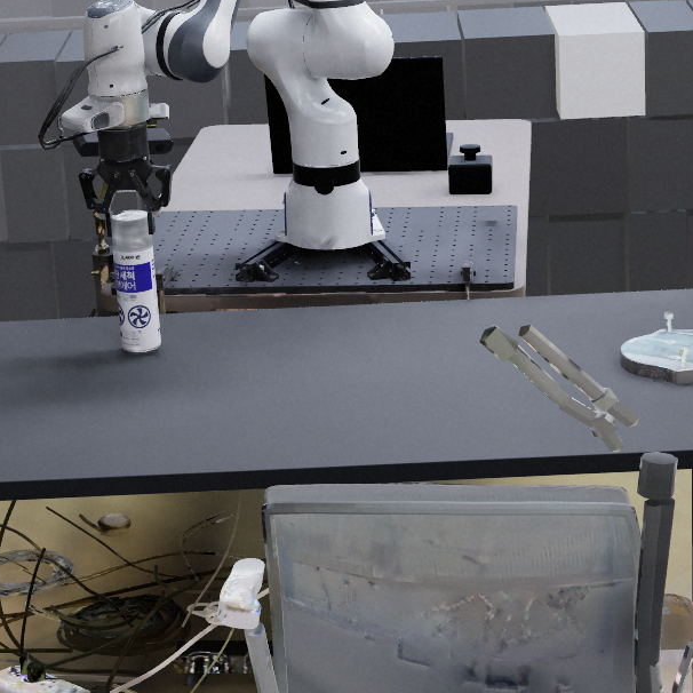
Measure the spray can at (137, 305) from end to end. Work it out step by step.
True span ≈ 15.9 cm
Endpoints: (133, 252), (142, 353)
Span in the image = √((142 - 133)² + (353 - 252)²) = 101 px
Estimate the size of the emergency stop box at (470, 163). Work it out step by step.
True span ≈ 9.3 cm
Endpoints: (470, 144), (470, 194)
Span in the image = 194 - 144 = 50 px
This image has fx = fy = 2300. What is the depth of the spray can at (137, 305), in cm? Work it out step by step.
Depth = focal length · true span / span in the image = 2300 · 15.9 / 101 = 362.1 cm
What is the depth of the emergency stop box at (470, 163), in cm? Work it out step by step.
Depth = focal length · true span / span in the image = 2300 · 9.3 / 50 = 427.8 cm
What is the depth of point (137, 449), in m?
3.115
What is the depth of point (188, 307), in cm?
374.3
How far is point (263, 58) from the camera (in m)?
3.766
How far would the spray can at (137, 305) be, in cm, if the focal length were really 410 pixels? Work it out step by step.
Depth = focal length · true span / span in the image = 410 · 15.9 / 101 = 64.5 cm
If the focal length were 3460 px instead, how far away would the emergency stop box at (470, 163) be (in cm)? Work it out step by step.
Depth = focal length · true span / span in the image = 3460 · 9.3 / 50 = 643.6 cm
